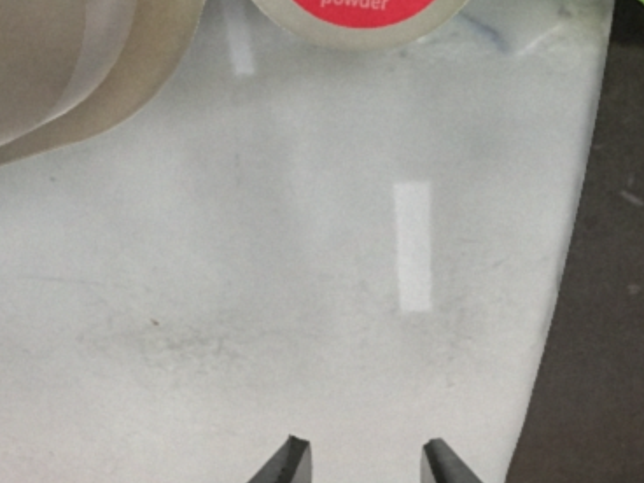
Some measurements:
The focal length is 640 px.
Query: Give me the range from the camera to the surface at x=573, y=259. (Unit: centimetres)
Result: 18.1 cm
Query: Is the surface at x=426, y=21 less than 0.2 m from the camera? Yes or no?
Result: yes
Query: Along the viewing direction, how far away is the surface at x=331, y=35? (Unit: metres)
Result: 0.074 m
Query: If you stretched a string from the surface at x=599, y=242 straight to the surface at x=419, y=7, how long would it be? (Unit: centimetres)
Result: 13.0 cm
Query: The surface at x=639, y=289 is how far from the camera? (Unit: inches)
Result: 7.4 in
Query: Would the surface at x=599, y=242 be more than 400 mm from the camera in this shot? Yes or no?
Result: no
